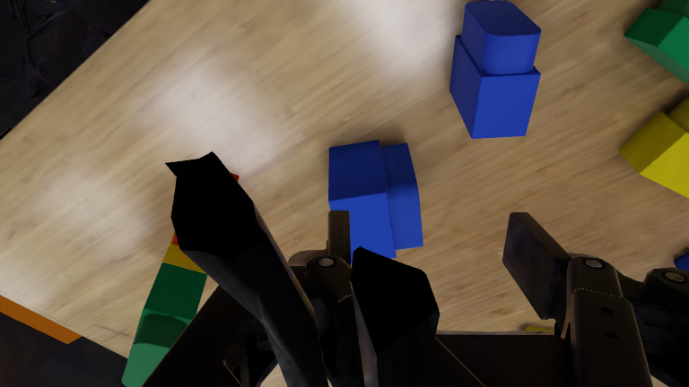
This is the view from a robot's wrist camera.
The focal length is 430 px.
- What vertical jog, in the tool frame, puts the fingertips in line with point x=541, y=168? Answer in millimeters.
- down 29 mm
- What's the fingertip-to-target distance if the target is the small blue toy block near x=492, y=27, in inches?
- roughly 4.8 in
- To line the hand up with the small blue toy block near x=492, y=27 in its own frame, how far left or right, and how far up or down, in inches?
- right 1.7 in; up 3.0 in
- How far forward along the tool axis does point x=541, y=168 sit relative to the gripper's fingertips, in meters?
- roughly 0.174 m
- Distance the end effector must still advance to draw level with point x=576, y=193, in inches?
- roughly 7.2 in
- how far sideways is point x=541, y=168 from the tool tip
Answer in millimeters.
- right 124 mm
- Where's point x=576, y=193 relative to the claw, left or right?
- right
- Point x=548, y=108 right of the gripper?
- yes
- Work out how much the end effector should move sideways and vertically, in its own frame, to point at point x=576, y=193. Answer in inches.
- right 6.3 in; down 2.1 in
